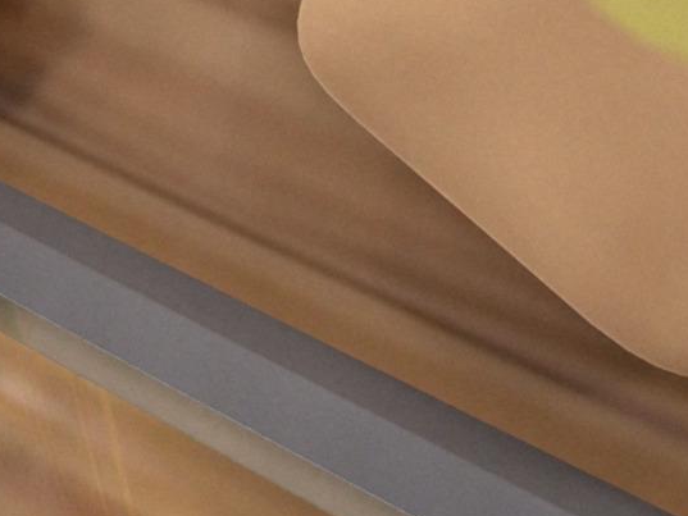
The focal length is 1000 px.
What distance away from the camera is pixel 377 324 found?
29.7cm

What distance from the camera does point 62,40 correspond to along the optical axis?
1.064 ft

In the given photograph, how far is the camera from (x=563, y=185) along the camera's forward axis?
0.22 meters

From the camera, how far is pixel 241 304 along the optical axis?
0.31 meters

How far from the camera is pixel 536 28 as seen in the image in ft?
0.68

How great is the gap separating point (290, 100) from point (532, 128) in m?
0.10

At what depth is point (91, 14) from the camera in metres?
0.32

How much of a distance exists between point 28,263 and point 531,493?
16.8 cm

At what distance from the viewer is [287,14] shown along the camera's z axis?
0.950 feet

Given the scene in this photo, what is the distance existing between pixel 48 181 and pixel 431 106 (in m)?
0.16

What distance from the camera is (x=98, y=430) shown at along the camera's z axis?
352 mm

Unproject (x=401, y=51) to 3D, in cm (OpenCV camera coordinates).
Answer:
(1.3, -4.5, 22.3)

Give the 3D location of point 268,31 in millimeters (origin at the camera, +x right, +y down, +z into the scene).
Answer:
(-22, -65, 293)

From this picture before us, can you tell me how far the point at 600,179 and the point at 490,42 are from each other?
1.46 inches

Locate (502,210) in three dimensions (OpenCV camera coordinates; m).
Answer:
(0.036, -0.011, 0.229)

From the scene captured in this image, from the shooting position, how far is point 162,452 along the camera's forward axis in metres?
0.34
